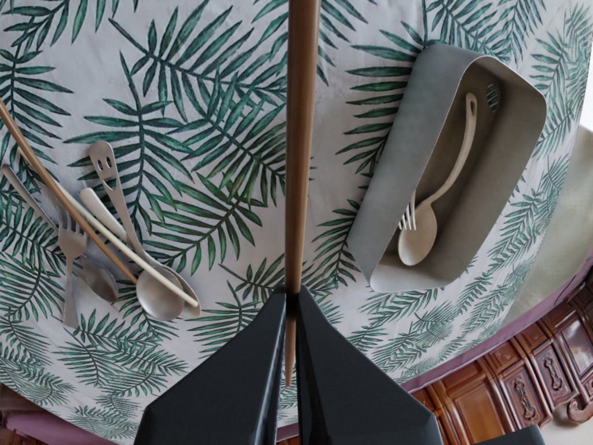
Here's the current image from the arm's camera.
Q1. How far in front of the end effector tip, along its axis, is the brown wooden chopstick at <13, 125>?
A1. ~4.3 cm

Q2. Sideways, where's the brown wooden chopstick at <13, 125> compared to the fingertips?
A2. 16.3 cm to the left

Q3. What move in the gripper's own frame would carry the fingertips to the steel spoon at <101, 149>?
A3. 13.4 cm to the left, 3.8 cm up, 9.5 cm forward

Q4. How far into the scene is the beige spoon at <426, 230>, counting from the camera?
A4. ~30.9 cm

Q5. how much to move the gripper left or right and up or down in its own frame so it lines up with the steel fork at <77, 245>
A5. 18.3 cm to the left, 4.0 cm down

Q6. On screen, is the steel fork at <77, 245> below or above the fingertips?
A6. above

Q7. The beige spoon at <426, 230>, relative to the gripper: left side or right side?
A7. right

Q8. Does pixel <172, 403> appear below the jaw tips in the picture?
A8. yes

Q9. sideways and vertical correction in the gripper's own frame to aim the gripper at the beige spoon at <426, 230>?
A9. 14.0 cm to the right, 7.5 cm down

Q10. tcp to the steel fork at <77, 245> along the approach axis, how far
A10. ~9.2 cm

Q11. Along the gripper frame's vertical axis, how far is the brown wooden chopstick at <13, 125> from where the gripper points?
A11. 7.2 cm up

